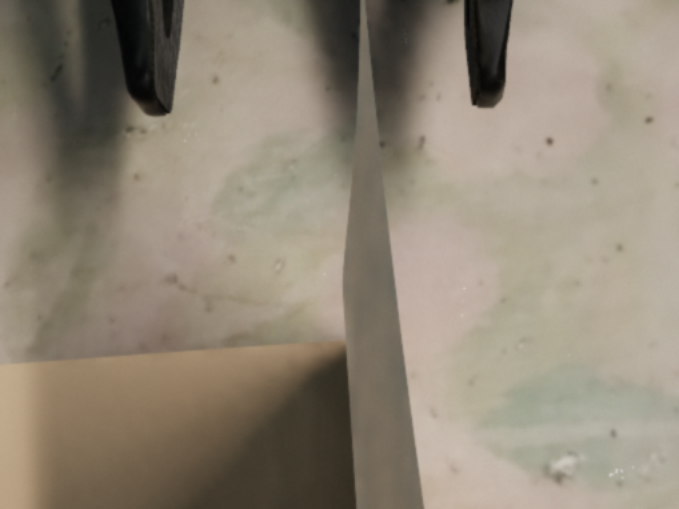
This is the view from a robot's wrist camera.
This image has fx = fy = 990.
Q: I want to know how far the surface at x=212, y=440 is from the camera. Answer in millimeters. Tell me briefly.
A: Looks like 203 mm.
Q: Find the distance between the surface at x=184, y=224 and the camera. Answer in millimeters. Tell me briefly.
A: 222 mm.
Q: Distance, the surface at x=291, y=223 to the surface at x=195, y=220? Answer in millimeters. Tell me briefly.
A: Straight line: 22 mm.
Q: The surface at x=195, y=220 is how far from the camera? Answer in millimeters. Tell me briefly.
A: About 222 mm from the camera.
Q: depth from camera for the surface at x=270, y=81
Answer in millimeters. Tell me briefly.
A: Roughly 233 mm.
